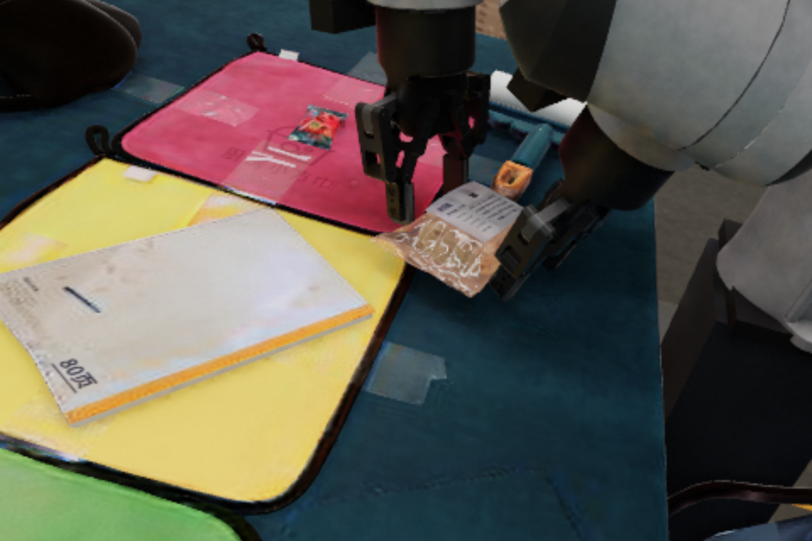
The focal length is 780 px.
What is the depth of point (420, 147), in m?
0.60
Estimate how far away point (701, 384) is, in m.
0.71
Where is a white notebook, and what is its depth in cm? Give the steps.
Position in the image: (176, 298)
Endpoints: (28, 353), (312, 247)
Size in the image = √((312 − 28)² + (353 − 247)²) = 303 px
Physical size ≈ 20.9 cm
Depth = focal length × physical size / size in the image = 780 × 20.9 / 303 = 53.8 cm
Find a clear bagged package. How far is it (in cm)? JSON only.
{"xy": [476, 215], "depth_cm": 62.2}
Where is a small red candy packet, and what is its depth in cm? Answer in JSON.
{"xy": [322, 132], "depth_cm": 76.3}
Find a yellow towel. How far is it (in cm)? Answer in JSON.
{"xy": [266, 420], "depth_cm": 48.0}
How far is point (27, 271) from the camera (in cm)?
53.0
